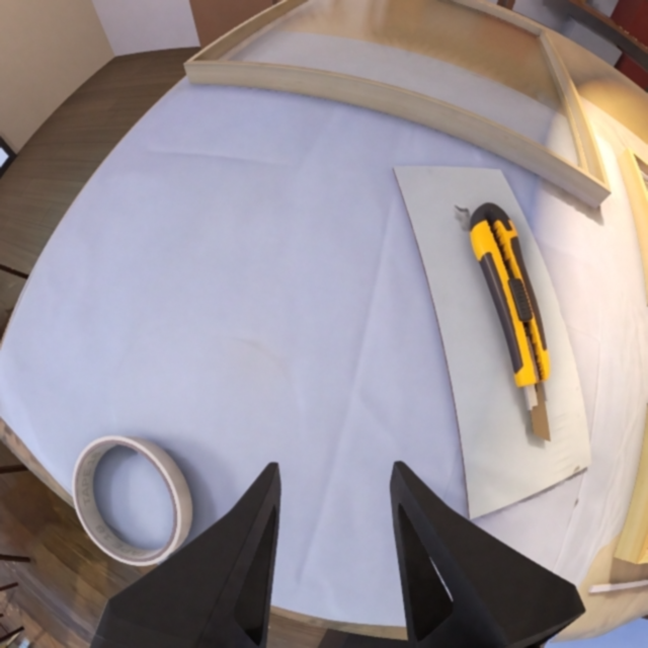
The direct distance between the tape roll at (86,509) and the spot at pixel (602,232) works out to 19.0 inches.
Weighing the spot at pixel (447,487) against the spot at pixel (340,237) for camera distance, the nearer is the spot at pixel (447,487).
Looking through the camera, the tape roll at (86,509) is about 5.5 inches away.
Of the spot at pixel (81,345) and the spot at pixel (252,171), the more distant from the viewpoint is the spot at pixel (252,171).
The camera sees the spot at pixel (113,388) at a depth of 7.0 inches.
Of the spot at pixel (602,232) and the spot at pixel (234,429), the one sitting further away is the spot at pixel (602,232).
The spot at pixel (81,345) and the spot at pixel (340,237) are 8.0 inches apart.
